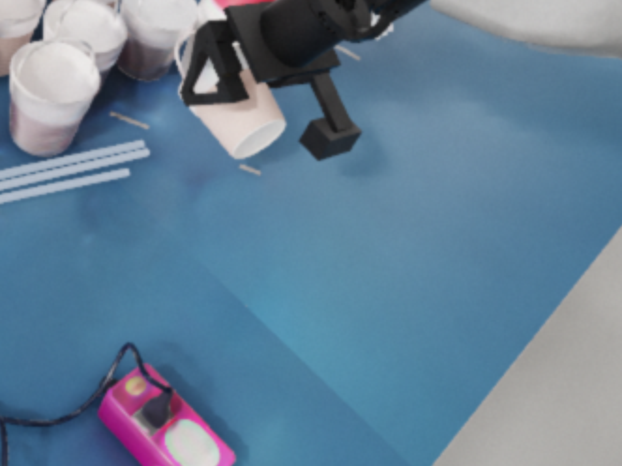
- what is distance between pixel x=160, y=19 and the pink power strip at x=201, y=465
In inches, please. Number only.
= 18.1
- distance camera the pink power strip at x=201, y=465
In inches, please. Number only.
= 24.8
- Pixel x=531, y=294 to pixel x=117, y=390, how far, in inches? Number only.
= 17.6
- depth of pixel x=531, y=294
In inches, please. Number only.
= 36.1
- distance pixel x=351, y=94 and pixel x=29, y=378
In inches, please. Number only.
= 19.4
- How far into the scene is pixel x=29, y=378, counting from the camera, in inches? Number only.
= 25.7
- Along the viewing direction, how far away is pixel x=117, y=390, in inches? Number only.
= 25.1
